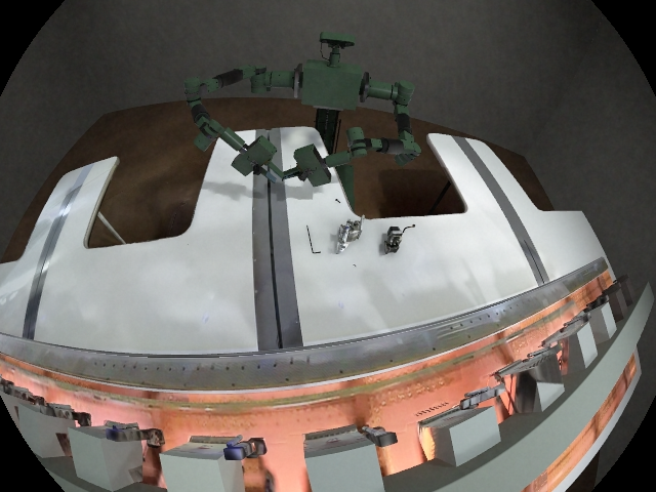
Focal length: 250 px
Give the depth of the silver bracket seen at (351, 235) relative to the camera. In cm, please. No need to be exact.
approx. 86 cm
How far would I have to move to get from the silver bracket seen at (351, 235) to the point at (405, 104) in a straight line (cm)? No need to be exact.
approx. 79 cm
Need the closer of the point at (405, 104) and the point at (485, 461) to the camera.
the point at (485, 461)
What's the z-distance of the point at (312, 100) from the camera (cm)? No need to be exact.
approx. 107 cm
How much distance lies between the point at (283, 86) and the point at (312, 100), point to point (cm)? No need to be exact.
approx. 17 cm
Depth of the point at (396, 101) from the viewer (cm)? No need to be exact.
approx. 110 cm
